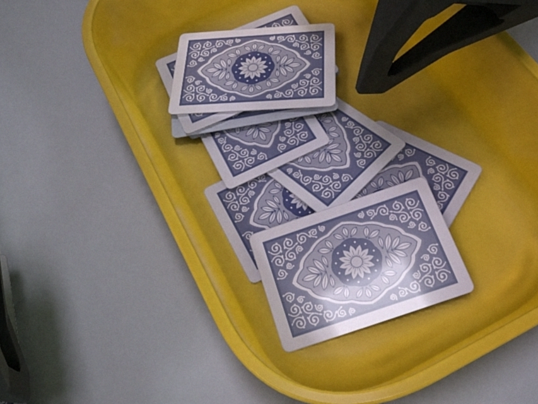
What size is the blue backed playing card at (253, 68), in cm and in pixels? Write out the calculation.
Real size ≈ 8.7 cm
Endpoints: (174, 72), (335, 64)
Size in the image = √((335 - 174)² + (72 - 64)²) = 161 px
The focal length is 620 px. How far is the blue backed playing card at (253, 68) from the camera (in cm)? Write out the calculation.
Depth = focal length × real size / size in the image = 620 × 8.7 / 161 = 33.5 cm
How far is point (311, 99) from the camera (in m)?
0.314
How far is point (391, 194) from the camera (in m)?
0.289
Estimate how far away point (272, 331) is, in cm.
27.7
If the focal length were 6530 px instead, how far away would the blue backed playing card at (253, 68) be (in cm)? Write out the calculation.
Depth = focal length × real size / size in the image = 6530 × 8.7 / 161 = 352.9 cm
